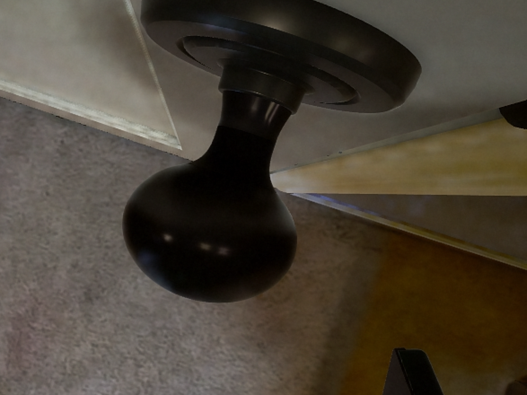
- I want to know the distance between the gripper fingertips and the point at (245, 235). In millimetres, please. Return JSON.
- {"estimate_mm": 28}
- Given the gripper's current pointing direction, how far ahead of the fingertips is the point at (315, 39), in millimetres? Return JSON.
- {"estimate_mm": 15}
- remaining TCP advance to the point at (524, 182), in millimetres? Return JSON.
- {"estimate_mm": 107}
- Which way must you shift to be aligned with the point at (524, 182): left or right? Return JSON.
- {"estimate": "right"}
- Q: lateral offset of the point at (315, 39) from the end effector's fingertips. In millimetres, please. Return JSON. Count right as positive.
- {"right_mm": 25}
